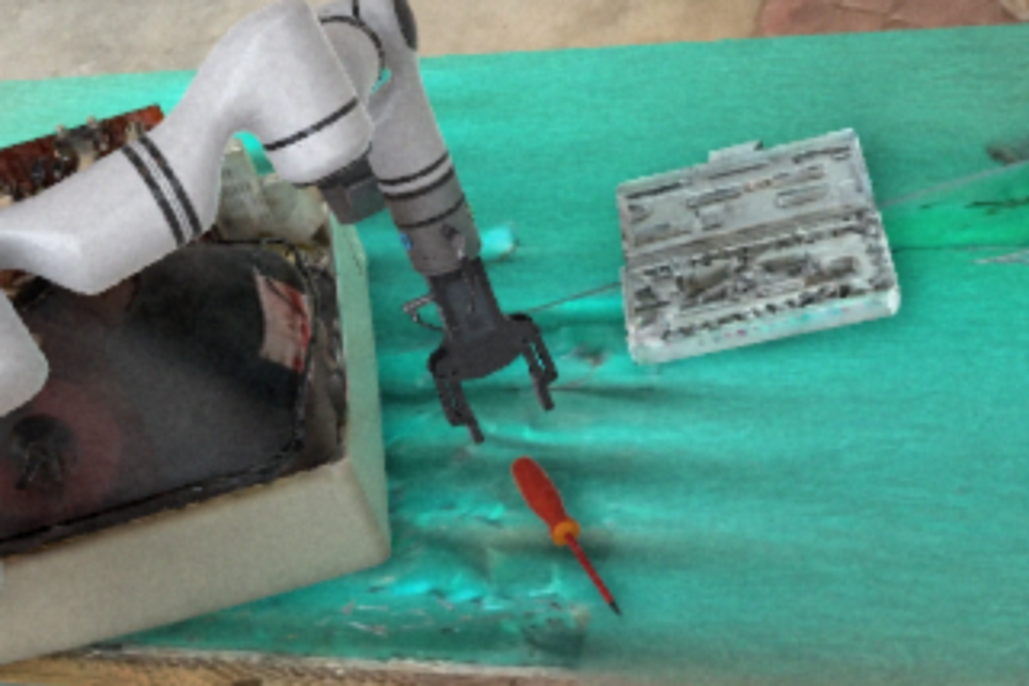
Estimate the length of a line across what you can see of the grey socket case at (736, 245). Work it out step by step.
Physical size: about 23.7 cm
Endpoints: (622, 269), (881, 216)
Size in the image = sqrt((881 - 622)^2 + (269 - 216)^2) = 264 px
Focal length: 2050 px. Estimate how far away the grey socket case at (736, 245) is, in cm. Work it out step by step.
Distance = focal length * physical size / size in the image = 2050 * 23.7 / 264 = 184.0 cm
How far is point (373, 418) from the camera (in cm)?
180.1
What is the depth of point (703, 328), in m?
1.797
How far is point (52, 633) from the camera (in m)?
1.717
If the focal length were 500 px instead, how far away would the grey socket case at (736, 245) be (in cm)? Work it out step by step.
Distance = focal length * physical size / size in the image = 500 * 23.7 / 264 = 44.9 cm
